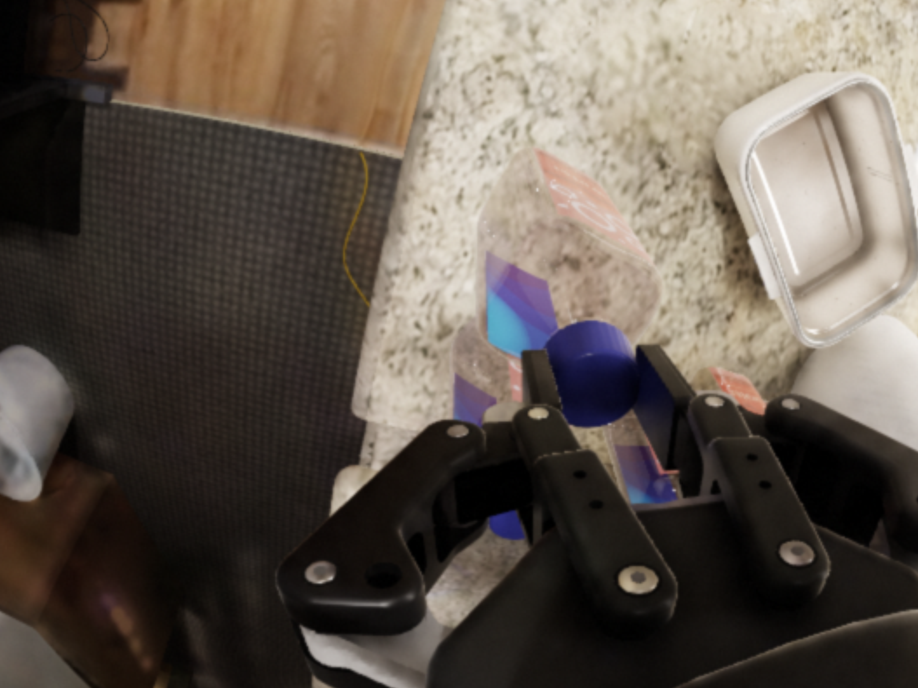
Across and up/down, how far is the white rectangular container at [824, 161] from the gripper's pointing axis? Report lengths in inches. To center the white rectangular container at [824, 161] on the tool axis, the gripper moves 8.6 in to the right and 2.5 in up.
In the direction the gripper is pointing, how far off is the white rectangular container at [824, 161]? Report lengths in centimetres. Roughly 20.8 cm ahead of the tips.
